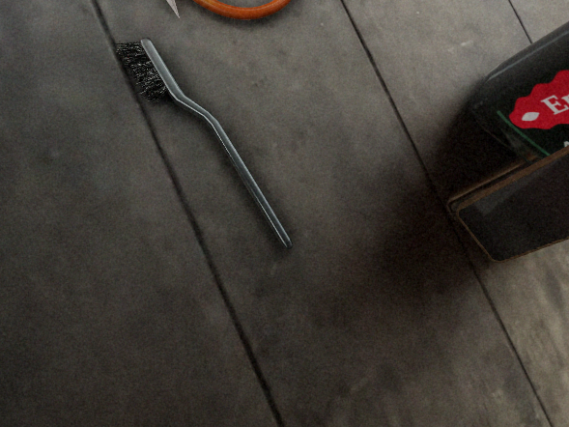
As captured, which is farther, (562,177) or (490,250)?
(490,250)

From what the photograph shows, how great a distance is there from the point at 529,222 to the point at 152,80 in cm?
29.4

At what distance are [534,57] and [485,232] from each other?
0.140 meters

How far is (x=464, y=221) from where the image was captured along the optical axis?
0.883ft

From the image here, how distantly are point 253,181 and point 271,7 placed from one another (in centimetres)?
13.9

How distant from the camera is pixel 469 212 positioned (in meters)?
0.263

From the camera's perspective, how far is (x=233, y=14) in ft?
0.796

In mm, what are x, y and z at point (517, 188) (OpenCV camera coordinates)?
(177, -20, 233)

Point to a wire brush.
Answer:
[164, 75]

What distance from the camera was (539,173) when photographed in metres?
0.220

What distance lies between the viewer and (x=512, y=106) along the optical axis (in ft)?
0.794

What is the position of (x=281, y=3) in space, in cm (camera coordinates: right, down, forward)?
(0.0, -16.8, 24.7)

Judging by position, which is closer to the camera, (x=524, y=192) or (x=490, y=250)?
(x=524, y=192)

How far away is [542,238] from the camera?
241 mm

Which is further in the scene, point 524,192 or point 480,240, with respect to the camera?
point 480,240

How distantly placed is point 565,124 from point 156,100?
29.9cm

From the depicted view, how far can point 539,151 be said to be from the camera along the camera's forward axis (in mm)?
262

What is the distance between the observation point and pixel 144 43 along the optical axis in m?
0.227
